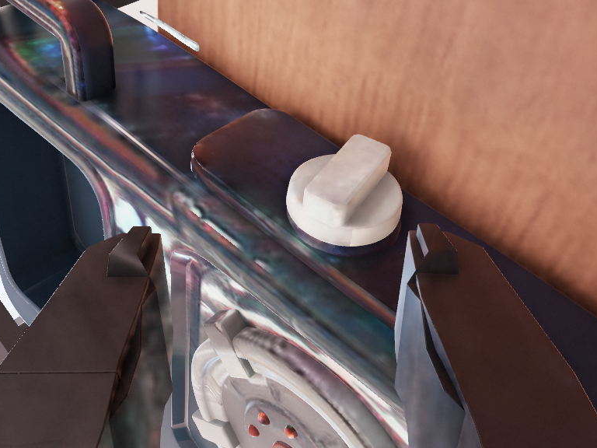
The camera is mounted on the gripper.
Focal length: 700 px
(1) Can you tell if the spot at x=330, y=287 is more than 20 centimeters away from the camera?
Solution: No
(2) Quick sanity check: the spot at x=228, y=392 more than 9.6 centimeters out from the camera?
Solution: Yes
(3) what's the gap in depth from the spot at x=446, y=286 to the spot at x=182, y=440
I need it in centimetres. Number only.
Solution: 15.9
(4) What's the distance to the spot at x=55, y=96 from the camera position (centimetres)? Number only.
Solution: 19.1
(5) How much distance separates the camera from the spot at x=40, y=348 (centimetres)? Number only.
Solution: 8.5
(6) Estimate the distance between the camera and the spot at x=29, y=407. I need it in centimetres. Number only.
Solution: 7.8
